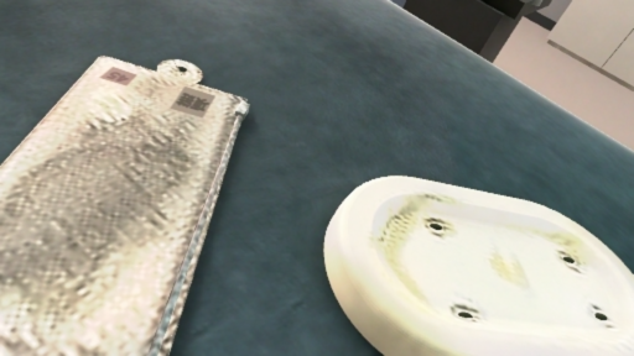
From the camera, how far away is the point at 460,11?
0.645m

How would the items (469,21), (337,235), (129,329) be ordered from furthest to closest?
1. (469,21)
2. (337,235)
3. (129,329)

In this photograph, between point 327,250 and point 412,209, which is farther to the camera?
point 412,209

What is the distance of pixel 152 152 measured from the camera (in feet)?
0.671

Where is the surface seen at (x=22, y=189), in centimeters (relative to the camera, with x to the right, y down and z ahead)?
(-11.1, 0.4, 16.9)

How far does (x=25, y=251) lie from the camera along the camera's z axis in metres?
0.152

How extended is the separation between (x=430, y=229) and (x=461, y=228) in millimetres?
19

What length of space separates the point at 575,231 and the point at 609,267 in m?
0.024

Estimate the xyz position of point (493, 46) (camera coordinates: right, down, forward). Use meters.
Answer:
(0.276, -0.206, 0.695)

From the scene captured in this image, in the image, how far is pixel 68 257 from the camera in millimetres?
155

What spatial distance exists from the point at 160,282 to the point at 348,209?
3.28 inches

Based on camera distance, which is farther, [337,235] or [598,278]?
[598,278]

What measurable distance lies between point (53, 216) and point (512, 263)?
0.199 m

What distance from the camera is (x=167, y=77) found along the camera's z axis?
0.251 m

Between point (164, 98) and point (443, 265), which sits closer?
point (443, 265)

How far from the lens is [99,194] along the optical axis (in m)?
0.178

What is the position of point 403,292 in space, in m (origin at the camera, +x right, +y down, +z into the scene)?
(0.034, 0.045, 0.173)

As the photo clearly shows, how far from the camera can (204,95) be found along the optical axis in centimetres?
24.9

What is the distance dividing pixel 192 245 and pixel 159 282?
0.020 metres

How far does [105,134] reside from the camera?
20.3 cm

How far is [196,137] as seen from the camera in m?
0.221

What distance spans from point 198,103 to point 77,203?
9.1 centimetres

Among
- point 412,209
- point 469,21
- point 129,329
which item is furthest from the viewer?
point 469,21
